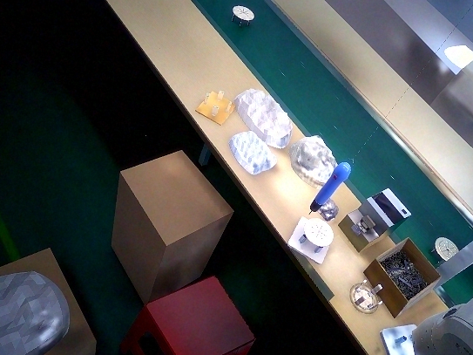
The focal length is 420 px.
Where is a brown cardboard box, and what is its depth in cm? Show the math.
Pixel: (371, 272)
Edges: (384, 252), (419, 299)
Apparent size = √((419 − 384)² + (299 − 252)²) = 59 px
Actual size ≈ 20.0 cm
Distance = focal length × actual size ÷ apparent size = 420 × 20.0 ÷ 59 = 142.4 cm
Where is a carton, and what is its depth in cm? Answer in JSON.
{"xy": [165, 221], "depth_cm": 153.7}
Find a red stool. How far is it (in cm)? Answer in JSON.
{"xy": [188, 324], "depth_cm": 146.5}
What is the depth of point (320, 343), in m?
2.13
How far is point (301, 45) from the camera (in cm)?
220.1
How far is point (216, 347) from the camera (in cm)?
145.5
